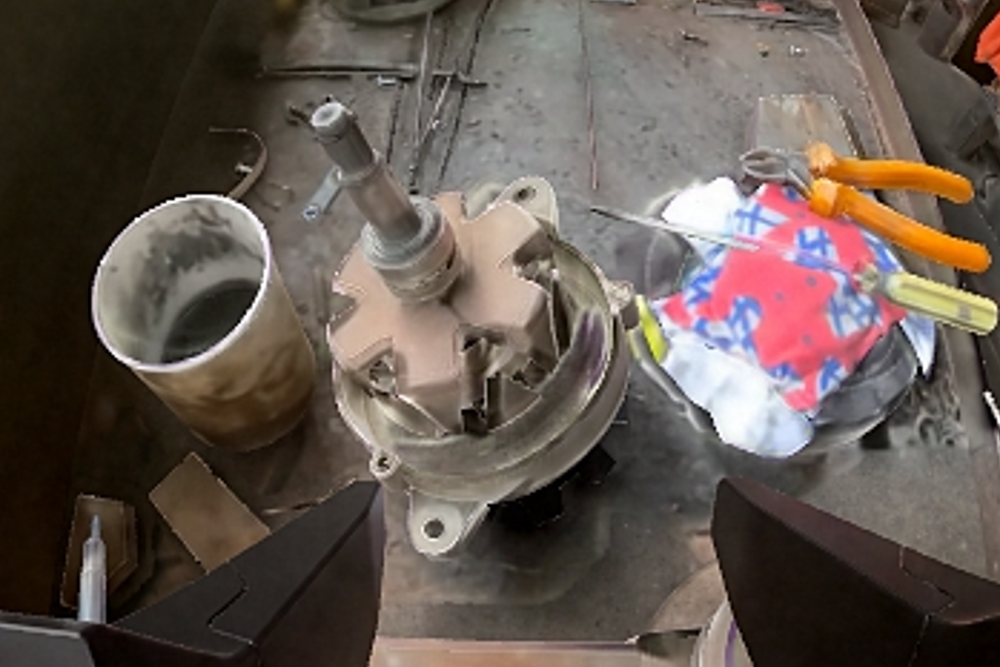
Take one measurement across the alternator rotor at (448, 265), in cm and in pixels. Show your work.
True size ≈ 9.3 cm
Endpoints: (335, 273), (552, 259)
Size in pixels = sqrt((552 - 335)^2 + (273 - 259)^2) = 217 px
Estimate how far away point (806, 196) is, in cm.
38.3
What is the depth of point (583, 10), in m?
0.514
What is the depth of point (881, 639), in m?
0.067
